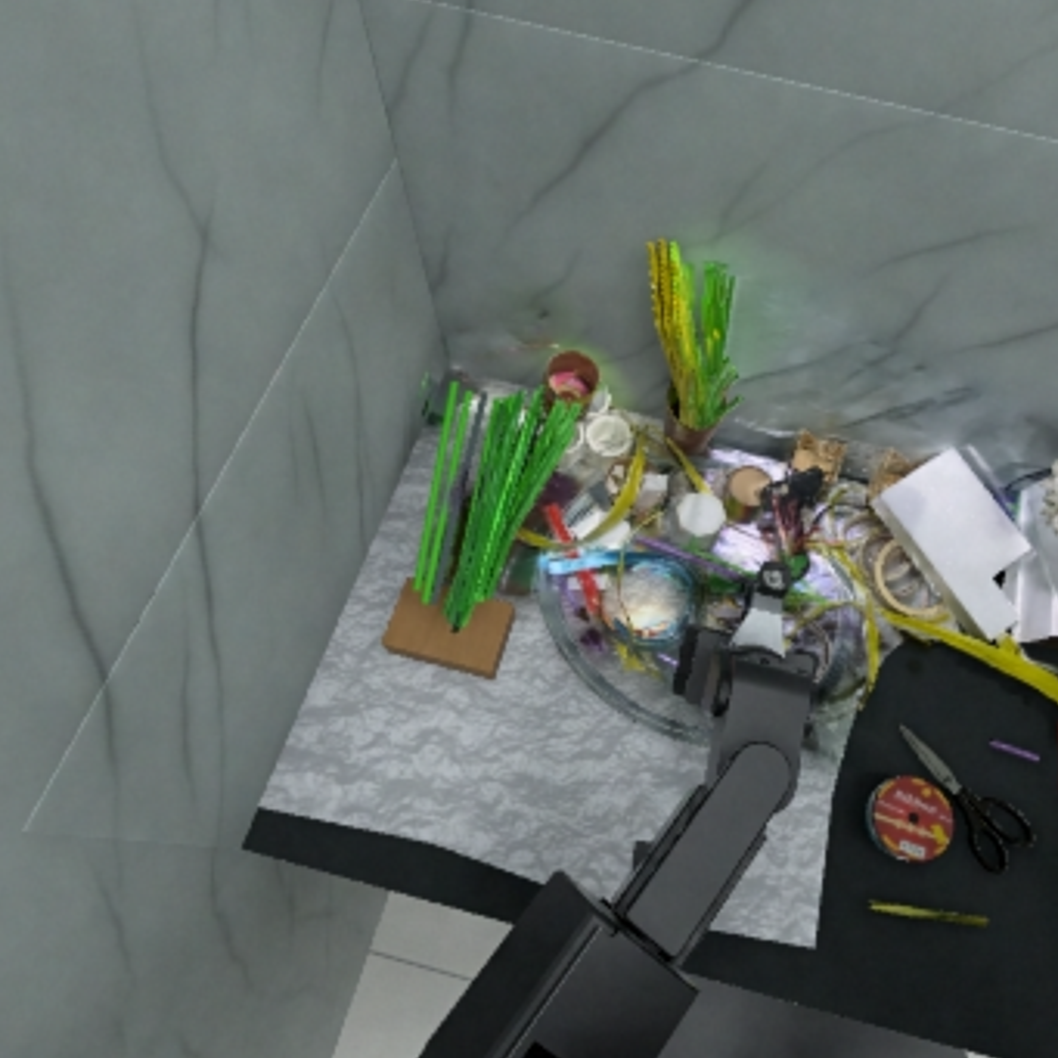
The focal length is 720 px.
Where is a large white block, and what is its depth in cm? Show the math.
Location: (947, 525)
Edge pixels: (912, 474), (1019, 616)
Size in the image = √((1019 − 912)² + (616 − 474)²) = 178 px
Physical size ≈ 19.0 cm
Depth = focal length × physical size ÷ size in the image = 720 × 19.0 ÷ 178 = 76.9 cm
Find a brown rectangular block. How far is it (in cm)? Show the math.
Location: (473, 653)
Edge pixels: (394, 614), (505, 642)
Size in the image = √((505 − 394)² + (642 − 614)²) = 114 px
Physical size ≈ 12.2 cm
Depth = focal length × physical size ÷ size in the image = 720 × 12.2 ÷ 114 = 77.1 cm
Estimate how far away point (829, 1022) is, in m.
1.084
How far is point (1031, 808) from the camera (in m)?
0.761
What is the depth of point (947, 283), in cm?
64.1
